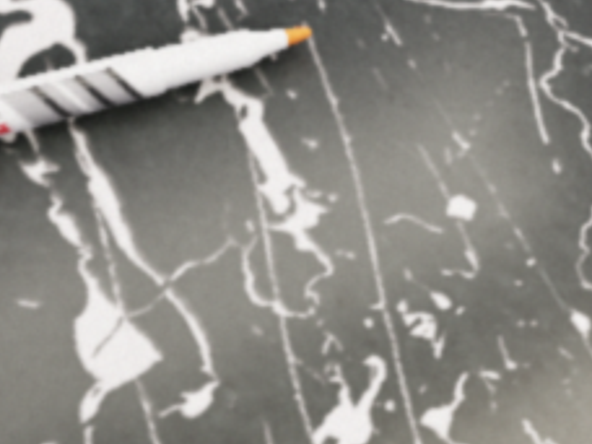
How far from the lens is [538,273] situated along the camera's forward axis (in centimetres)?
23.0

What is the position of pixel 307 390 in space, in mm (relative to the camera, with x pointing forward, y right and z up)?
(212, 2, -33)

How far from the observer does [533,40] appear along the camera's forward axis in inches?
10.24

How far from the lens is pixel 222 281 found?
0.221 m

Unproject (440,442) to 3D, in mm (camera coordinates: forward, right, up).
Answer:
(210, 28, -44)

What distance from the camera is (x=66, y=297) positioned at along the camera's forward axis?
216 mm

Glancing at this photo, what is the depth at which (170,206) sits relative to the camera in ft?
0.749

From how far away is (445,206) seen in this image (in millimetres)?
236

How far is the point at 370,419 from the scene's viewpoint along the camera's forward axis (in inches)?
8.31

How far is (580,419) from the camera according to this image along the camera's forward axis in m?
0.215

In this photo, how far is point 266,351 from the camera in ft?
0.707

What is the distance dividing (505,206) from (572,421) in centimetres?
5.1

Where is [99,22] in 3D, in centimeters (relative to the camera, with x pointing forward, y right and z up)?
(24.8, -4.3, 4.4)
